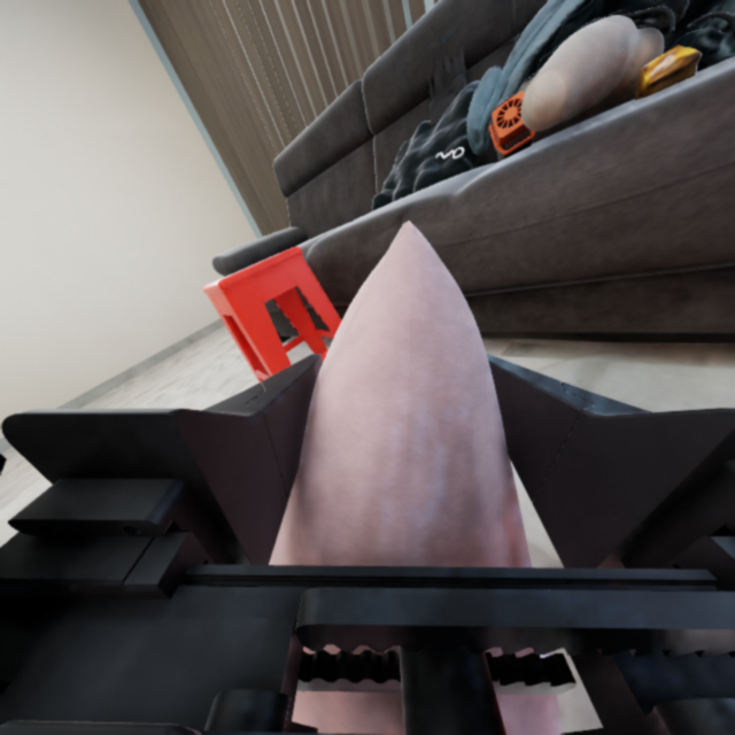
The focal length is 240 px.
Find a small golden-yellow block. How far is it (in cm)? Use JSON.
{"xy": [649, 77], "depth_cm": 39.1}
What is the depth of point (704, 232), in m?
0.35
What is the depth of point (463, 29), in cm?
75.4
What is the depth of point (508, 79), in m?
0.55
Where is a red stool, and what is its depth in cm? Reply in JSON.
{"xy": [281, 273], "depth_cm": 66.4}
